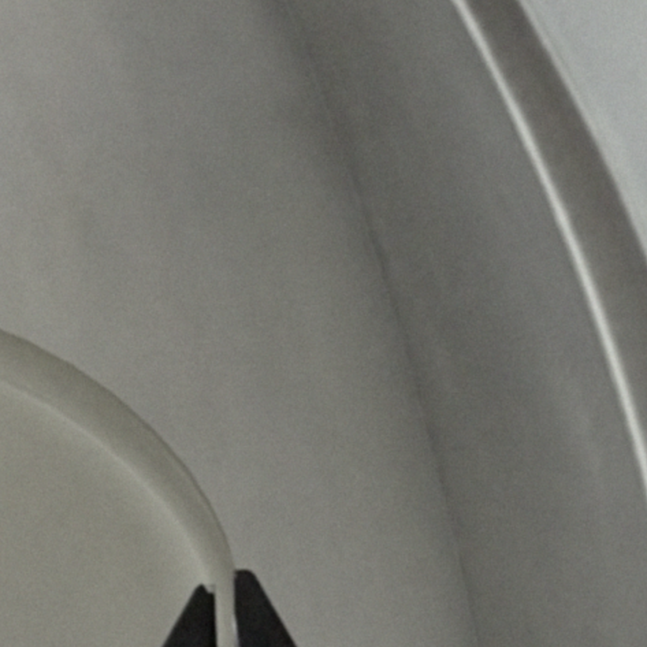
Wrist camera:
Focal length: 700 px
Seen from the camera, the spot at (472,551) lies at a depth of 36.8 cm.
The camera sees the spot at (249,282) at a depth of 42.7 cm.
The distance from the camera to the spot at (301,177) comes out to 47.0 cm.
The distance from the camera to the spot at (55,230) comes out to 39.5 cm.
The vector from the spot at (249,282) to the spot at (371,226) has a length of 8.5 cm.
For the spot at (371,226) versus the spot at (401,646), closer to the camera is the spot at (401,646).
